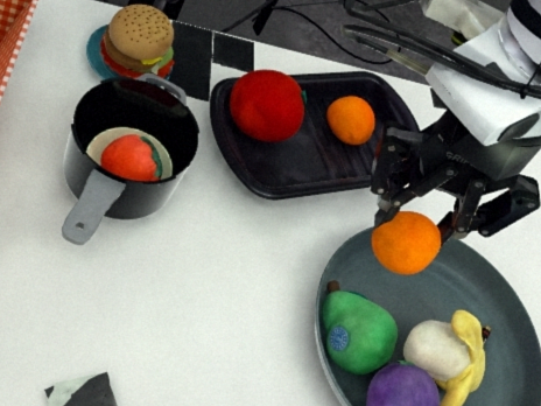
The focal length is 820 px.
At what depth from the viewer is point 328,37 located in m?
2.179

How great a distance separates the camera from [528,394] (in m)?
0.822

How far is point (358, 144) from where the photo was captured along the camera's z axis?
919 millimetres

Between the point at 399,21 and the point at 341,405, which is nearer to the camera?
the point at 341,405

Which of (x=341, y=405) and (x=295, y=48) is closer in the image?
(x=341, y=405)

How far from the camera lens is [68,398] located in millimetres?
680

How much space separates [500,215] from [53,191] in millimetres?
404

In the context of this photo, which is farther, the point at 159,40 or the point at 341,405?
the point at 159,40

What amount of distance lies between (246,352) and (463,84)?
13.99 inches

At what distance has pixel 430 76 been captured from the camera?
1.730 feet

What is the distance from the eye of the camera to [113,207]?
2.457 ft

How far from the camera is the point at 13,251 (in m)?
0.728

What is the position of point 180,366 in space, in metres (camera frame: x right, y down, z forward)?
(-0.079, 0.142, 0.730)

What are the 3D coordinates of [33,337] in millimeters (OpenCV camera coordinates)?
(-197, 111, 696)

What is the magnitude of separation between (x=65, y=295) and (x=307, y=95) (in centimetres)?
37.1

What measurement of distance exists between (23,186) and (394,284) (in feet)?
1.247

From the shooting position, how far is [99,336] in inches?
28.25
